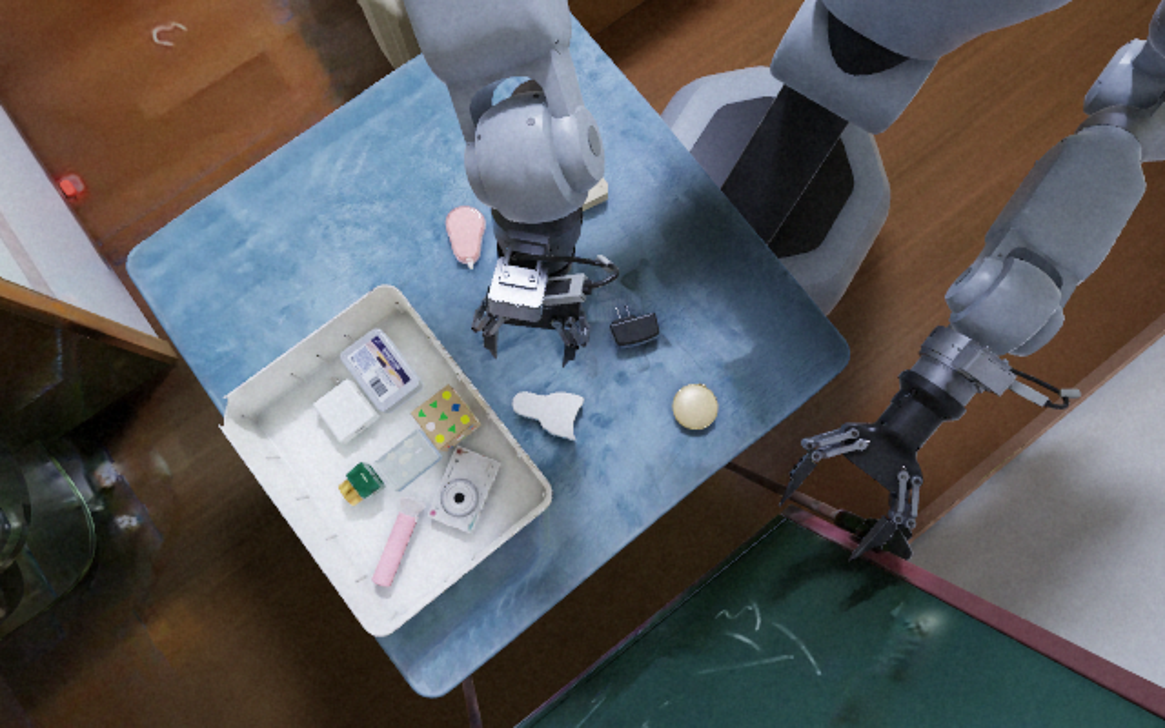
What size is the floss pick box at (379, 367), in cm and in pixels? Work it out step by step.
Actual span ≈ 9.4 cm
Edges: (358, 340), (405, 402)
Apparent span = √((405 − 358)² + (402 − 340)²) = 78 px
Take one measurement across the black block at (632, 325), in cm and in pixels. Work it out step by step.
Actual span ≈ 6.3 cm
Edges: (608, 330), (656, 321)
Apparent span = √((656 − 608)² + (330 − 321)²) = 49 px
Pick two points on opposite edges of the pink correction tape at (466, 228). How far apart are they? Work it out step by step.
Actual span ≈ 7.6 cm
Edges: (466, 206), (466, 263)
Apparent span = 263 − 206 = 57 px
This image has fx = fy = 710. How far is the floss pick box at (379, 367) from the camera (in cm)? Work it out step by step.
Depth = focal length × actual span / apparent span = 710 × 9.4 / 78 = 85.6 cm
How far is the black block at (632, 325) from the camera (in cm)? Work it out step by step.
Depth = focal length × actual span / apparent span = 710 × 6.3 / 49 = 91.3 cm
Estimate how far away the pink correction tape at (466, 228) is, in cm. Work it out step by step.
Depth = focal length × actual span / apparent span = 710 × 7.6 / 57 = 94.7 cm
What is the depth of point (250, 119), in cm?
168.1
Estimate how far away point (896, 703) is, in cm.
66.2
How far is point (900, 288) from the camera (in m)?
1.675
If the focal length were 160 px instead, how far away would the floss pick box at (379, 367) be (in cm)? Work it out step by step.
Depth = focal length × actual span / apparent span = 160 × 9.4 / 78 = 19.3 cm
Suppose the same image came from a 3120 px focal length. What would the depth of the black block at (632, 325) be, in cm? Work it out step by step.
Depth = focal length × actual span / apparent span = 3120 × 6.3 / 49 = 401.1 cm
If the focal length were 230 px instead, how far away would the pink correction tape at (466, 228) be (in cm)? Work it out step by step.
Depth = focal length × actual span / apparent span = 230 × 7.6 / 57 = 30.7 cm
